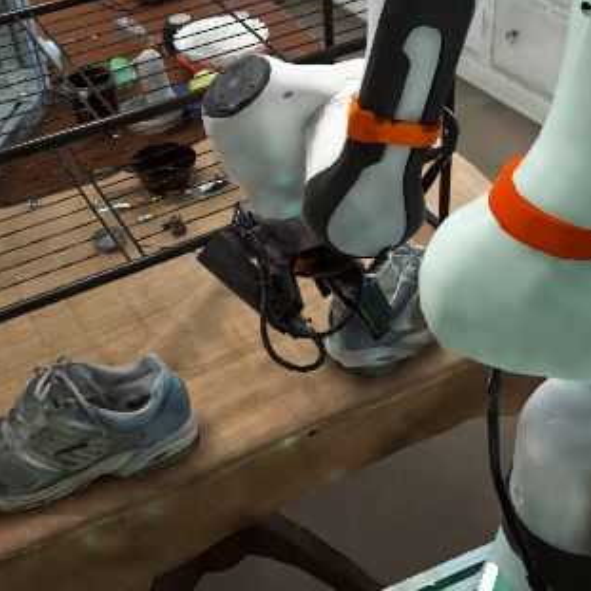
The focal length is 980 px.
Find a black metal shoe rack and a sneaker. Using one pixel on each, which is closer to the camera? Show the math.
Black metal shoe rack: pixel (57, 4), depth ≈ 112.9 cm
Sneaker: pixel (67, 445), depth ≈ 95.2 cm
Compare the depths: 95.2 < 112.9
Closer to the camera: sneaker
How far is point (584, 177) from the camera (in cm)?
52.7
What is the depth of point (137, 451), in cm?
98.0
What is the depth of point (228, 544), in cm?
146.8
